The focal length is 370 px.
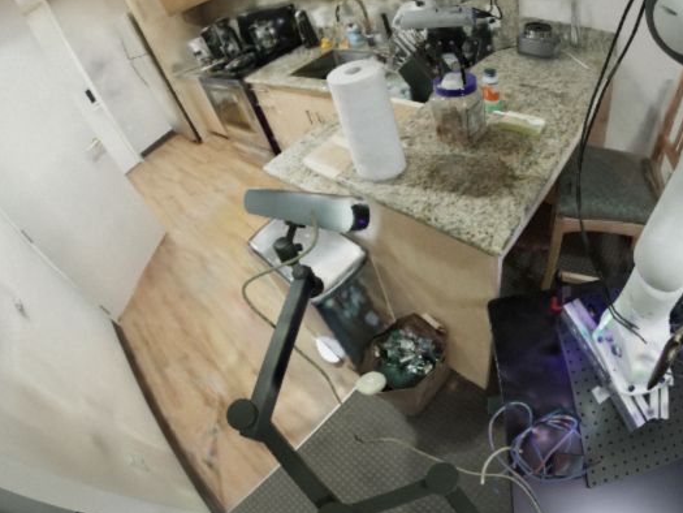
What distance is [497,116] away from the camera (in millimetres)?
972

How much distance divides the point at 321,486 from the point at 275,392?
0.117 meters

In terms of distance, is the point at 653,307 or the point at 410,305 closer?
the point at 653,307

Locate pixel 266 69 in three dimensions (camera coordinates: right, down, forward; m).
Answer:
(-0.508, -1.233, 2.208)

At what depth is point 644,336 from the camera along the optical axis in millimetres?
524

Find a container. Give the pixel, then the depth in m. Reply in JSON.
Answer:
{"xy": [465, 112], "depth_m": 0.827}

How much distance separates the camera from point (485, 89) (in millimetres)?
962

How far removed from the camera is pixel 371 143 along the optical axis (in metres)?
0.838

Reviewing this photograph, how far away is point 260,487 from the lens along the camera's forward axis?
139.7 cm

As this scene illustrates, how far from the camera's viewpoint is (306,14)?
2114 mm

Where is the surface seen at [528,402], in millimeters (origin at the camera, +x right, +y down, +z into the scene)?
(400, 318, 684)

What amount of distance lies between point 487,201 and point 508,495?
1.127 m

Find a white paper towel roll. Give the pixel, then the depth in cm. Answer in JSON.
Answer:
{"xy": [357, 80], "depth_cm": 72.2}

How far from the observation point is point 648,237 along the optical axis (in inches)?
14.96

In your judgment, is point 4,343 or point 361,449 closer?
point 4,343

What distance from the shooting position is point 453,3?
54.8 cm

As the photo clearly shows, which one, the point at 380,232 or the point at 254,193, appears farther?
the point at 380,232

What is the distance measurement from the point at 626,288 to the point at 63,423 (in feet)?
5.235

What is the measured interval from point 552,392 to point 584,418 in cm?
9.8
